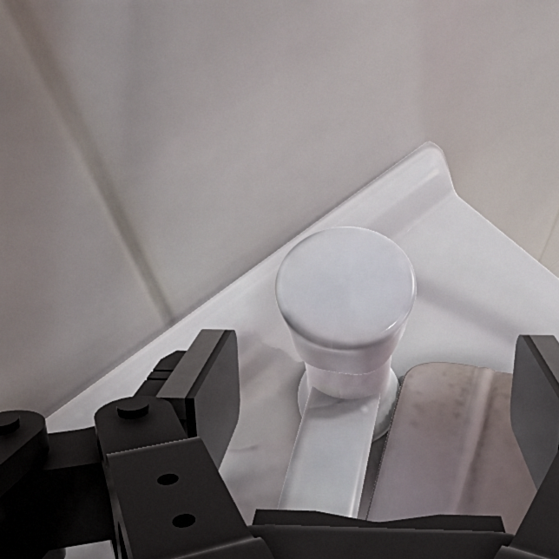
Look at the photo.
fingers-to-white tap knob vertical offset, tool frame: up 1 cm
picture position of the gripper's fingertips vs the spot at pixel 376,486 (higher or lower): higher
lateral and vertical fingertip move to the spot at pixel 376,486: right 0 cm, down 7 cm
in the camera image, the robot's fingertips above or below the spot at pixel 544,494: above
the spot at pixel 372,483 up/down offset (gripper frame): down 8 cm
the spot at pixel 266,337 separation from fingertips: 13 cm
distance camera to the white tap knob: 20 cm
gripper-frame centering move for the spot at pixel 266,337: left 4 cm, down 4 cm
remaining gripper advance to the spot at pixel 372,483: 9 cm
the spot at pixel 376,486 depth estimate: 24 cm
